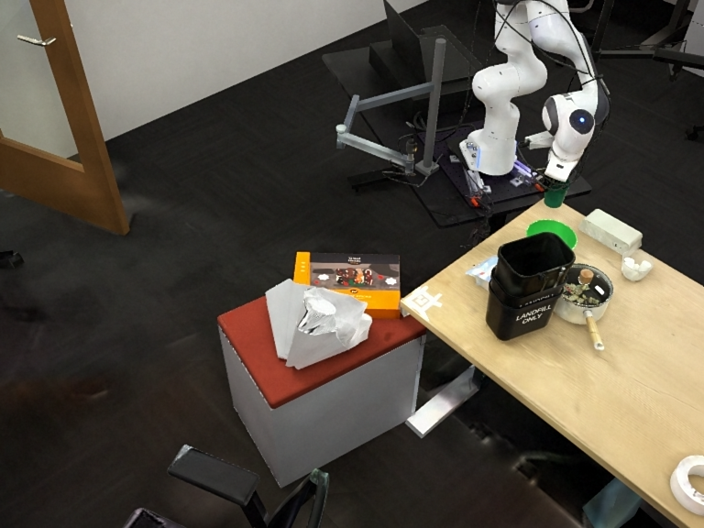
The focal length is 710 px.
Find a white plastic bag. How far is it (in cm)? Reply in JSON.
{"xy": [321, 313], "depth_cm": 196.3}
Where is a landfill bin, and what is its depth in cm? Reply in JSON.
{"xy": [514, 263], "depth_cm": 193.3}
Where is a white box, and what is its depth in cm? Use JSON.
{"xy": [615, 231], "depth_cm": 224.7}
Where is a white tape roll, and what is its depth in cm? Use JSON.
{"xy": [692, 467], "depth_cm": 169.1}
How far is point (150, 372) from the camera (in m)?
2.811
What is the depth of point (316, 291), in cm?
204.0
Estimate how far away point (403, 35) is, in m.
2.773
